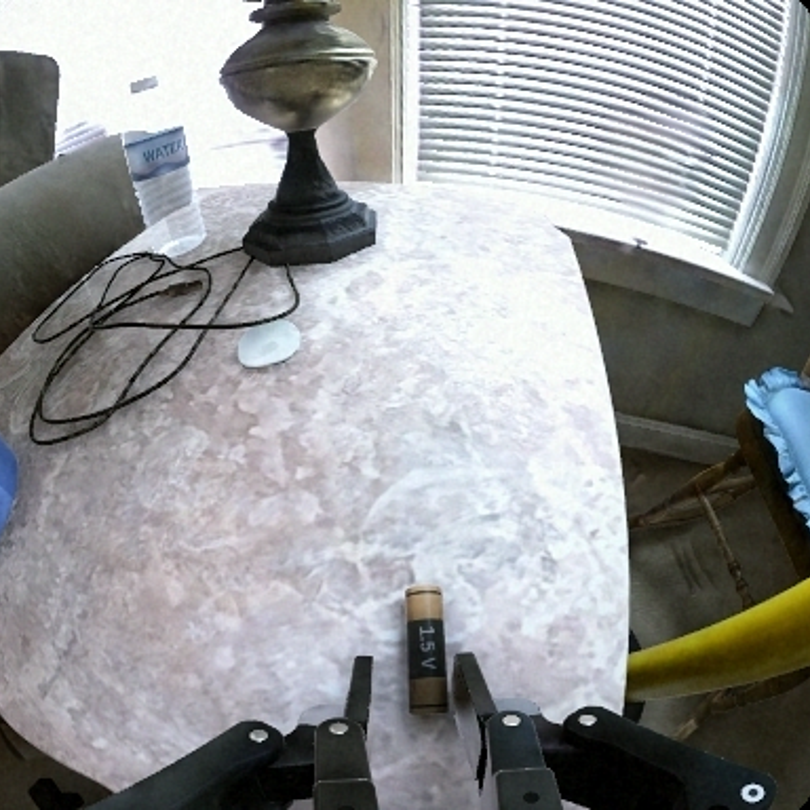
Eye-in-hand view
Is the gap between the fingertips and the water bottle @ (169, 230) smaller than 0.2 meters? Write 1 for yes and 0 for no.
0
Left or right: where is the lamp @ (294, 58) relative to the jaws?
left
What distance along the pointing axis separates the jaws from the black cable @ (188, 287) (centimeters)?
16.7 centimeters
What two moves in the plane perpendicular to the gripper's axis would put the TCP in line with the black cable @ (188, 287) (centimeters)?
left by 17.9 centimeters / up by 20.8 centimeters
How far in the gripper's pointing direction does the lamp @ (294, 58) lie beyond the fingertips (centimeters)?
5.4 centimeters
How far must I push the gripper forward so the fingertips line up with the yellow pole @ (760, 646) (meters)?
0.040 meters
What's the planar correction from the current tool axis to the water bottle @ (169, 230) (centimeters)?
left by 23.2 centimeters / up by 28.9 centimeters
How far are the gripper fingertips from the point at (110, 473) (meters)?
0.187 meters
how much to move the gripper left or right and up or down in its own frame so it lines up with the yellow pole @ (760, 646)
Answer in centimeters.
right by 24.8 centimeters / down by 6.9 centimeters
